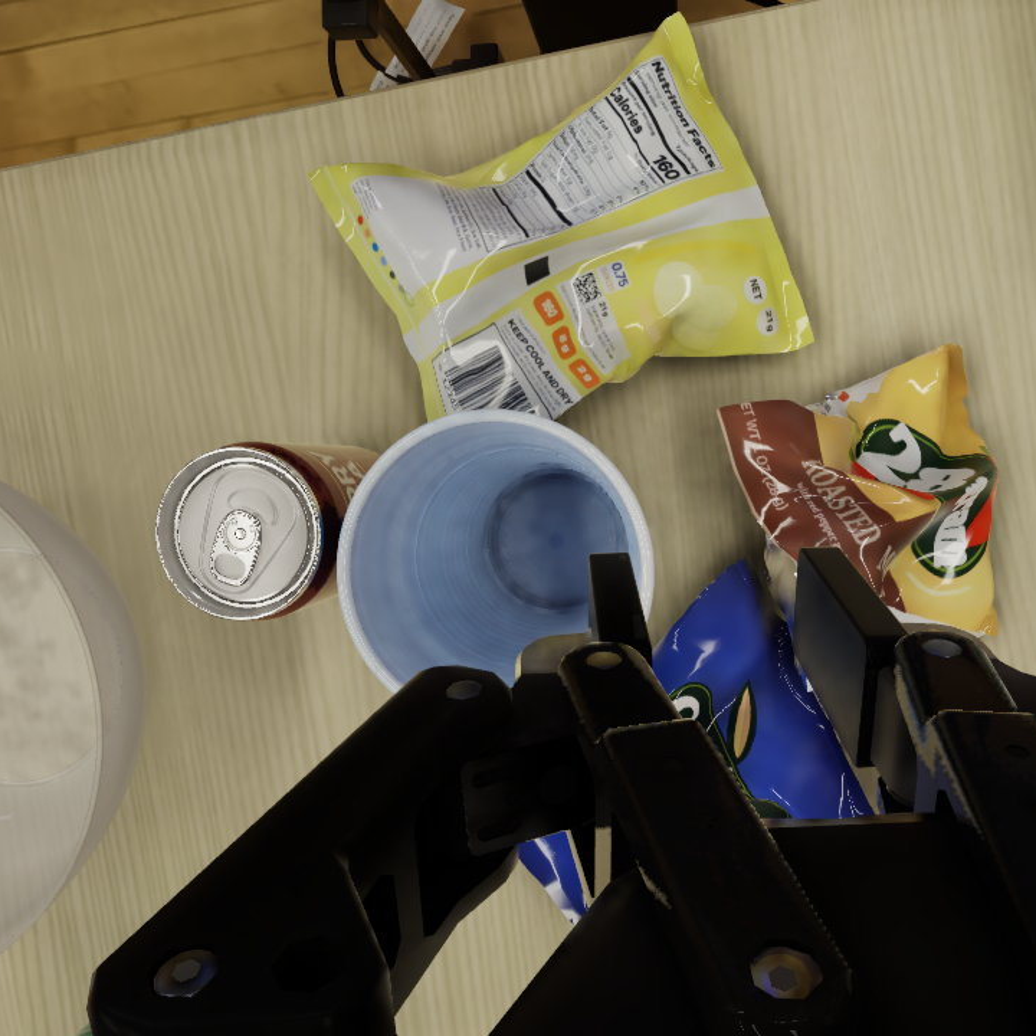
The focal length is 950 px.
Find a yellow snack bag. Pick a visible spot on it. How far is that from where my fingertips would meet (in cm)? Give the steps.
Where the fingertips would meet: pixel (709, 601), depth ≈ 17.2 cm
Yellow snack bag: pixel (487, 287), depth ≈ 32.9 cm
Ahead = object depth - fingertip depth = 32.9 - 17.2 = 15.7 cm
Right of the fingertips ≈ -5.4 cm
Down from the fingertips ≈ -9.5 cm
Distance = √(ahead² + right² + down²) = √(15.7² + (-5.4)² + (-9.5)²) = 19.1 cm
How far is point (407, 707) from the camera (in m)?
0.11
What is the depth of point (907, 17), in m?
0.36
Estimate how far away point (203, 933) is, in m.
0.08
